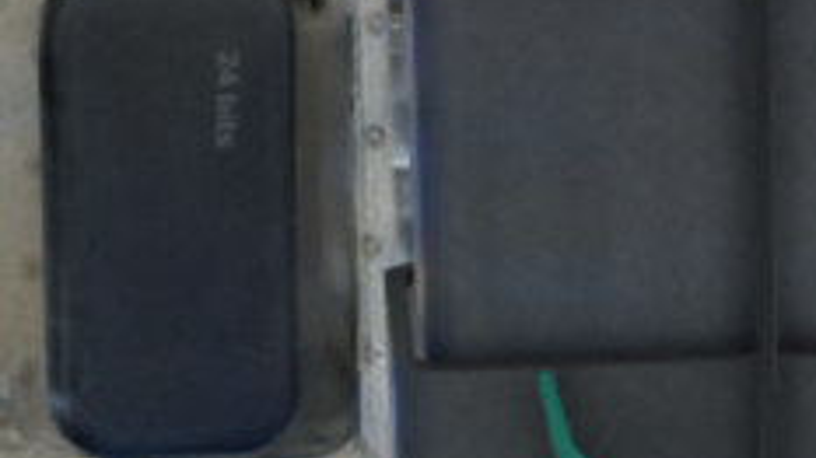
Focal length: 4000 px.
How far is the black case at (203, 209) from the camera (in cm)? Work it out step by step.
Physical span: about 10.8 cm
Opposite edges: (42, 209), (300, 209)
Span in the image = 300 - 42 = 258 px
Depth = focal length * physical span / span in the image = 4000 * 10.8 / 258 = 167.4 cm
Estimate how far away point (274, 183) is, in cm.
169.9
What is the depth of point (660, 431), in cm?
106.9
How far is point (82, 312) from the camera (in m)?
1.692
